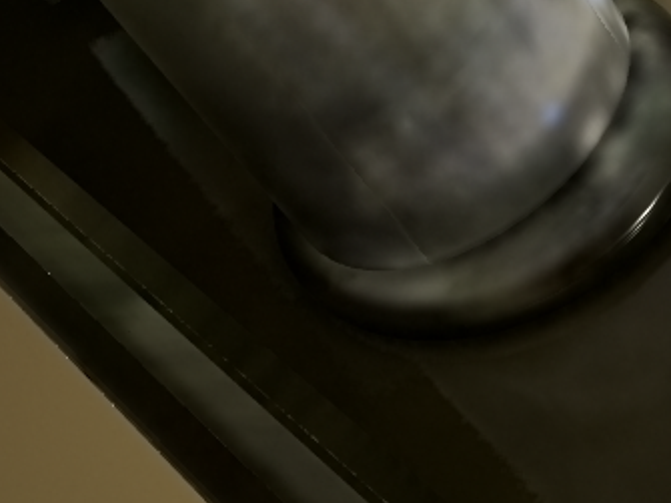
Prompt: Compare the depth of point (227, 93) and point (109, 133). Which is farther?
Response: point (109, 133)

Prompt: In this image, which is closer: point (123, 95) or point (609, 425)?
Response: point (609, 425)

Prompt: Give the depth of point (207, 1) relative to the camera. (Unit: m)
Response: 0.642 m

Prompt: Please report the distance between the lens and the paper towel holder at (585, 241). (Unit: m)
Response: 0.679 m

Prompt: Checking: how far is point (253, 67) from my camera right now? (Unit: m)
Response: 0.658 m

Prompt: Depth of point (427, 395) from the viewer? (Unit: m)
Response: 0.695 m

Prompt: In three-dimensional space, how far apart are point (109, 133) and the paper towel holder at (585, 241)? (Unit: m)
Response: 0.296 m

